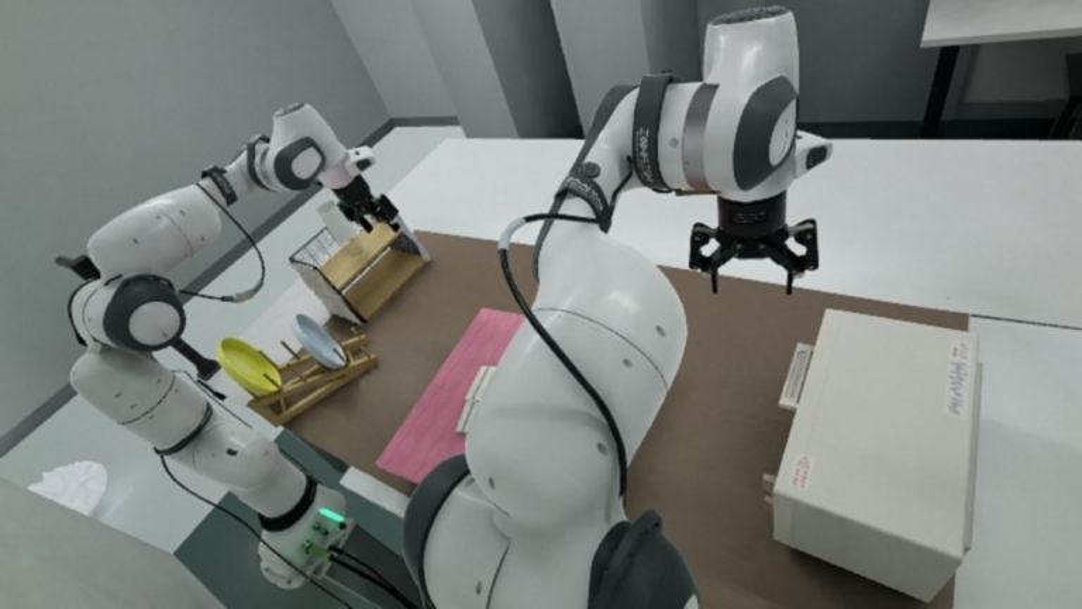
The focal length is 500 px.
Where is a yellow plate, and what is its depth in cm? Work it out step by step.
Position in the image: (243, 360)
Opposite edges: (219, 343), (275, 390)
Span in the image = √((275 − 219)² + (390 − 343)²) = 73 px
Actual span ≈ 17.8 cm
Depth = focal length × actual span ÷ span in the image = 500 × 17.8 ÷ 73 = 121.9 cm
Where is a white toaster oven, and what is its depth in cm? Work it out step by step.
Position in the image: (905, 417)
Opposite edges: (856, 573), (899, 320)
Span in the image = √((899 − 856)² + (573 − 320)²) = 257 px
Actual span ≈ 38.8 cm
Depth = focal length × actual span ÷ span in the image = 500 × 38.8 ÷ 257 = 75.5 cm
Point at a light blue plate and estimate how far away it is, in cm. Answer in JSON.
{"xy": [313, 331], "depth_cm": 141.3}
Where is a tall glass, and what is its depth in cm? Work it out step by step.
Position in the image: (333, 216)
Opposite edges: (323, 203), (360, 256)
Span in the image = √((360 − 323)² + (256 − 203)²) = 65 px
Actual span ≈ 18.6 cm
Depth = focal length × actual span ÷ span in the image = 500 × 18.6 ÷ 65 = 143.1 cm
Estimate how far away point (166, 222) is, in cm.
82.1
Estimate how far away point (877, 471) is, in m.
0.669
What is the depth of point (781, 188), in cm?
53.5
